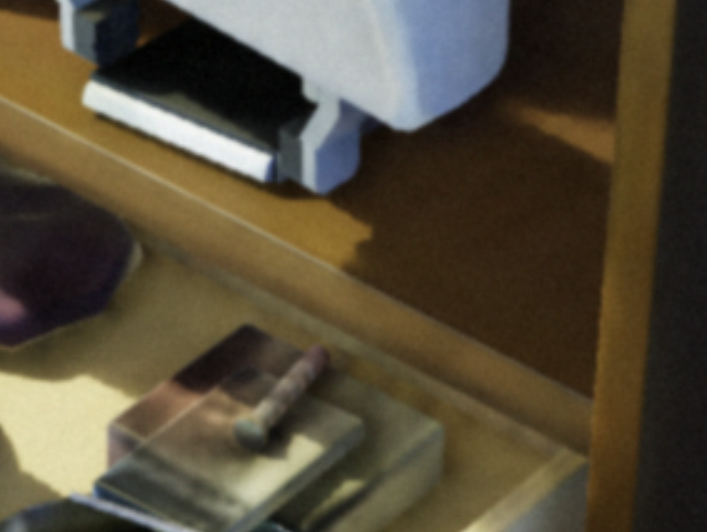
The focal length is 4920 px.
the long bolt at 256,423 depth (m)	1.5
distance between the long bolt at 256,423 and point 675,323 (m)	0.2
distance camera to point 36,148 (m)	1.5
Euclidean distance point 403,393 to point 286,36 (m)	0.2
